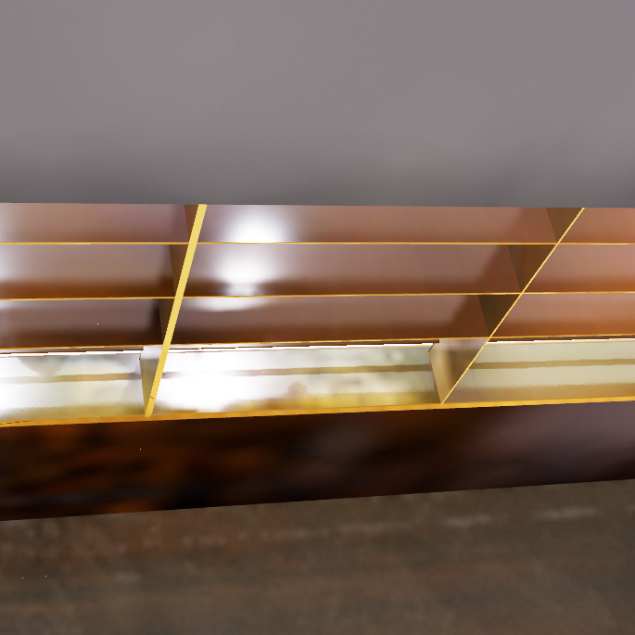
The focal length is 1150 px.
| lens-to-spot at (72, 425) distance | 246 cm |
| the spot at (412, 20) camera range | 129 cm |
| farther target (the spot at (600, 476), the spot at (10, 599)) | the spot at (600, 476) |
